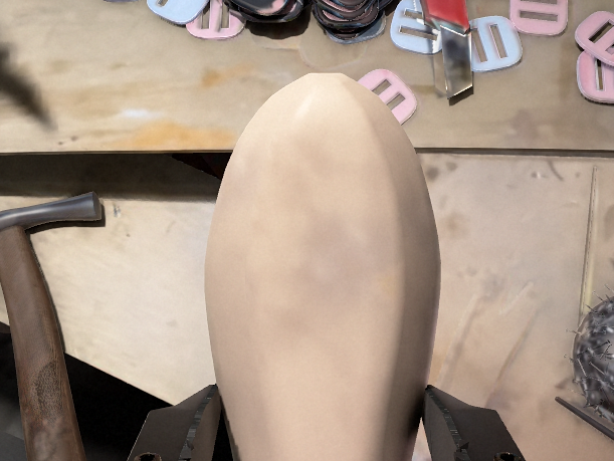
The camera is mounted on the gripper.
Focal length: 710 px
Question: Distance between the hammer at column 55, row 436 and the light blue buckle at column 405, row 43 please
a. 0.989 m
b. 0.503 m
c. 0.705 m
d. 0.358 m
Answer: d

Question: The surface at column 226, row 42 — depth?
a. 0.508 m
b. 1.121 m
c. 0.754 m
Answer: a

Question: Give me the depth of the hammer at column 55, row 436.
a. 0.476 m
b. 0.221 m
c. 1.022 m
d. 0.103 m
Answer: a

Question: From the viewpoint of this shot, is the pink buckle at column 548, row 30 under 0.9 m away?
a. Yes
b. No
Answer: a

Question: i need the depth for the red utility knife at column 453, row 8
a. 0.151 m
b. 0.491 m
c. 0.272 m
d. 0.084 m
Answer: b

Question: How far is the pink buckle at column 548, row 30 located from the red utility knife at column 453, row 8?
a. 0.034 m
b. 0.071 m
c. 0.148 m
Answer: b

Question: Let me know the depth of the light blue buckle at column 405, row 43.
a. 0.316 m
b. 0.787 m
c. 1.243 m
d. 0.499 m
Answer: d

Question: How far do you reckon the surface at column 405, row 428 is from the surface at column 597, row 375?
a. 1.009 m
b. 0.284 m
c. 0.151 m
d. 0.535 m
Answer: b

